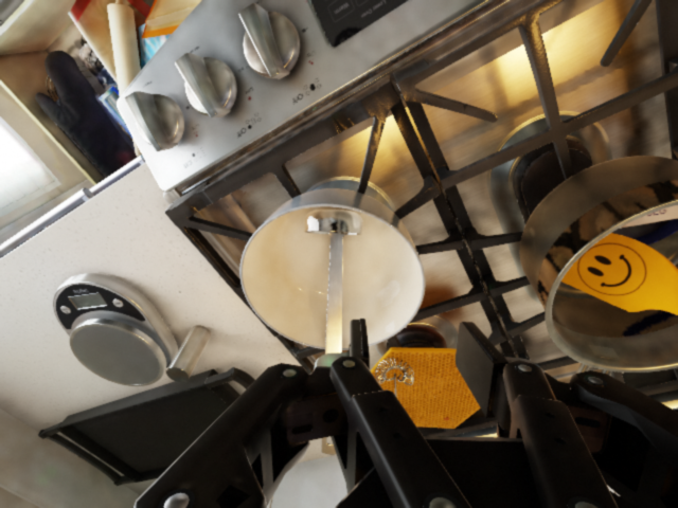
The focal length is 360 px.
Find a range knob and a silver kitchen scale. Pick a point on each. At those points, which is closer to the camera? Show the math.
Range knob: at (154, 110), depth ≈ 35.4 cm
Silver kitchen scale: at (89, 313), depth ≈ 53.8 cm
Compare the depths: 35.4 < 53.8
Closer: range knob
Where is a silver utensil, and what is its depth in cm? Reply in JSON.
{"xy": [317, 222], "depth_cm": 33.1}
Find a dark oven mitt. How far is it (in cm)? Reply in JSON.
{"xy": [82, 108], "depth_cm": 100.4}
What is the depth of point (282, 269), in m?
0.420
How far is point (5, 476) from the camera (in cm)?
72.9
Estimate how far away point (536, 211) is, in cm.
33.7
